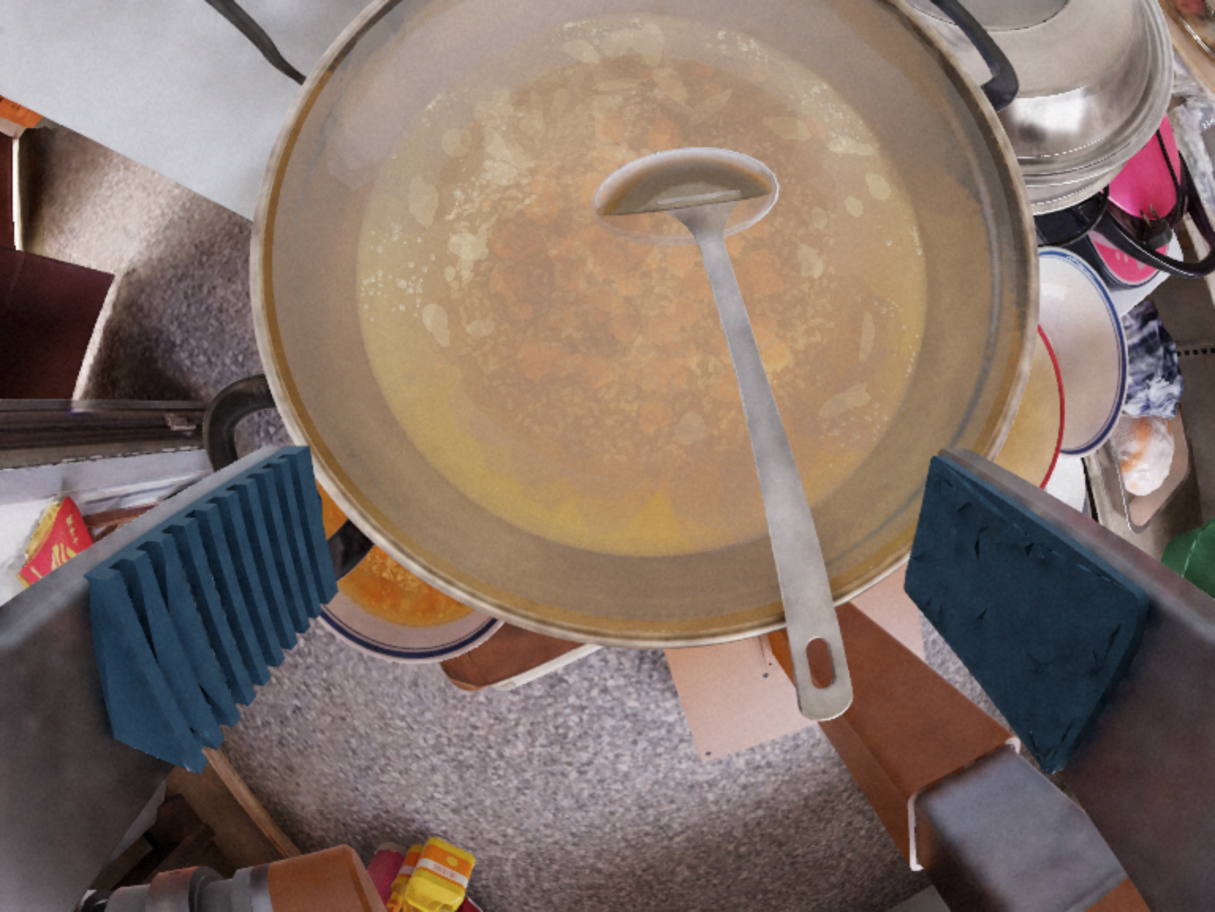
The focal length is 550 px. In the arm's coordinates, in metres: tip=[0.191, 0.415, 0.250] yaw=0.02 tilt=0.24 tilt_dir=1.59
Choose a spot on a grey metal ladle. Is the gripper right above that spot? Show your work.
Grey metal ladle: pixel (687, 198)
Going straight down, the gripper lands at: (615, 449)
Gap right in the image ~ 0.032 m
Gap up in the image ~ 0.117 m
Image right, in the arm's axes = (cos(yaw), sin(yaw)) = (cos(0.02), sin(0.02)) = (1.000, 0.020)
Image up, in the arm's axes = (-sin(yaw), cos(yaw)) = (-0.020, 1.000)
Move = gap right * image right + gap up * image up = 0.032 * (1.000, 0.020) + 0.117 * (-0.020, 1.000) = (0.030, 0.118) m
Goal = tip + move = (0.191, 0.415) + (0.030, 0.118) = (0.221, 0.533) m
Length of the move = sqrt(0.030**2 + 0.118**2) = 0.122 m
Lined up (within 0.02 m)? 0.122 >= 0.02, so no
